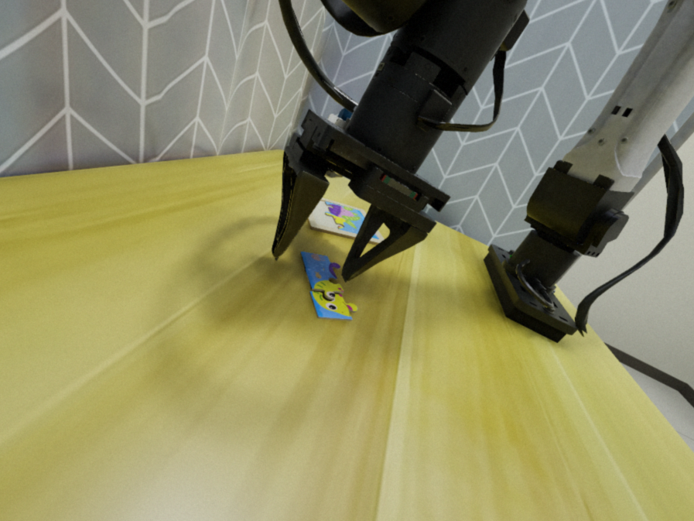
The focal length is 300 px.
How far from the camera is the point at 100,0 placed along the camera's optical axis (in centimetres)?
22.6

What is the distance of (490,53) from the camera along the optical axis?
0.550 ft

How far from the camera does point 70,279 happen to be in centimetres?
16.4

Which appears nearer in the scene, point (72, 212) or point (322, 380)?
point (322, 380)

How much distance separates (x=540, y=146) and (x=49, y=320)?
27.30 inches

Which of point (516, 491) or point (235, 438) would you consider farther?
point (516, 491)

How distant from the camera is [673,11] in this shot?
0.264 m

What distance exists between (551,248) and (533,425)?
9.19 inches

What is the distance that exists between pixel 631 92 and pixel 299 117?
0.598m

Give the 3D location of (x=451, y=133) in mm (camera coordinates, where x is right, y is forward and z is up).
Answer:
(204, 590, 251)

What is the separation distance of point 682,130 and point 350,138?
0.740 meters

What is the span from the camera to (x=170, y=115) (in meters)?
0.325

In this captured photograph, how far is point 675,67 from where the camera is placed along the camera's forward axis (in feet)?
0.872

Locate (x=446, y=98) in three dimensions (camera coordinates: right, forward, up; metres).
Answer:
(0.056, 0.170, 0.092)

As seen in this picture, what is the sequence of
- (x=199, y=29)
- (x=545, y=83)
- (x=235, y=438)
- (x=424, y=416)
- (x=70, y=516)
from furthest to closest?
(x=545, y=83), (x=199, y=29), (x=424, y=416), (x=235, y=438), (x=70, y=516)

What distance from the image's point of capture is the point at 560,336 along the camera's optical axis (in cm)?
34.9

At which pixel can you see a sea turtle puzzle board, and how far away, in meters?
(317,223), 0.362 meters

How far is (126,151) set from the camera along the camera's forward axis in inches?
12.08
